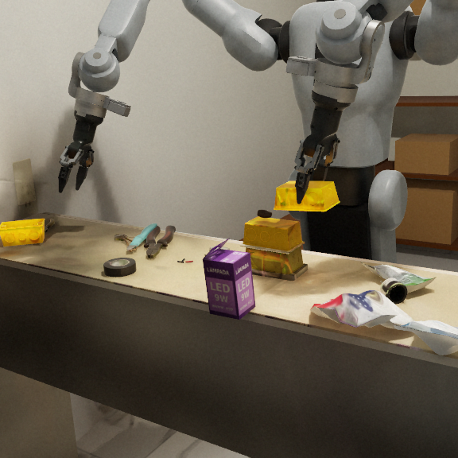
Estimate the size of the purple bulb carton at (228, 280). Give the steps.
Actual size ~ 13.1 cm
Opposite edges: (224, 241), (233, 318)
Size in pixels = sqrt((233 - 224)**2 + (318 - 241)**2) = 78 px
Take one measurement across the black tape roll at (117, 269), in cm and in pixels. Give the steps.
Actual size ~ 6.4 cm
Opposite edges: (104, 269), (135, 265)
Size in pixels = sqrt((135 - 104)**2 + (269 - 265)**2) = 31 px
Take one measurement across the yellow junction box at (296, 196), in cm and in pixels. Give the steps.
Actual size ~ 11.4 cm
Opposite edges: (275, 196), (337, 196)
Size in pixels = 337 - 275 = 62 px
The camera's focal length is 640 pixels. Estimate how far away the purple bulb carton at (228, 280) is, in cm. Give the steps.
Distance = focal length * actual size / size in pixels = 640 * 13.1 / 78 = 107.5 cm
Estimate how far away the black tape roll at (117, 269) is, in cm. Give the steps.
Distance = focal length * actual size / size in pixels = 640 * 6.4 / 31 = 132.1 cm
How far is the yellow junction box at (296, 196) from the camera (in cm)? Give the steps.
Distance = focal length * actual size / size in pixels = 640 * 11.4 / 62 = 117.7 cm
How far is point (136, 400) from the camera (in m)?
1.387
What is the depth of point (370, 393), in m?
1.046
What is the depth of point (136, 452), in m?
2.126
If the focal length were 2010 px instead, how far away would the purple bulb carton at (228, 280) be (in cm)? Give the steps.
Distance = focal length * actual size / size in pixels = 2010 * 13.1 / 78 = 337.6 cm
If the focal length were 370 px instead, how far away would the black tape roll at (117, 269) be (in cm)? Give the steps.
Distance = focal length * actual size / size in pixels = 370 * 6.4 / 31 = 76.4 cm
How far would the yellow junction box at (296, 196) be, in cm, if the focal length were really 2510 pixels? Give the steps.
Distance = focal length * actual size / size in pixels = 2510 * 11.4 / 62 = 461.5 cm
